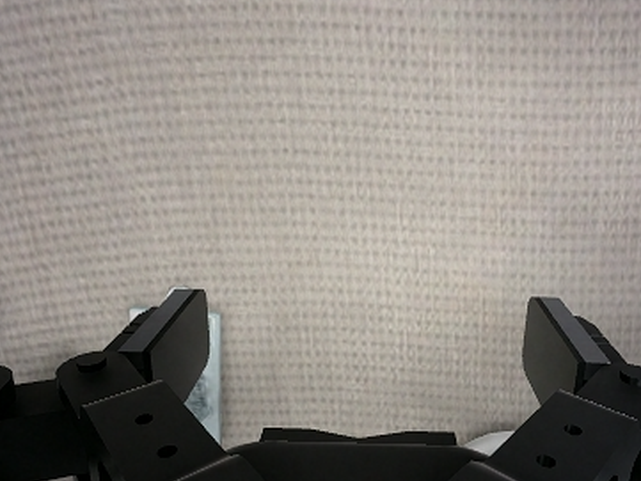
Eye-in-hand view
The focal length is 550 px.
(1) Is the spot at x=540, y=425 nearer to the point the photo was taken from than the spot at x=359, y=364? Yes or no?
Solution: yes
(2) Can you measure the spot at x=183, y=187 to the spot at x=206, y=465? Tell me briefly.
Solution: That's roughly 39.4 cm.
(3) What distance is the spot at x=183, y=187 from the camera at? Tell me briefly.
Solution: I'd say 44.9 cm.
(4) How far is the spot at x=540, y=425 to the spot at x=474, y=73? Tell me briefly.
Solution: The distance is about 36.0 cm.
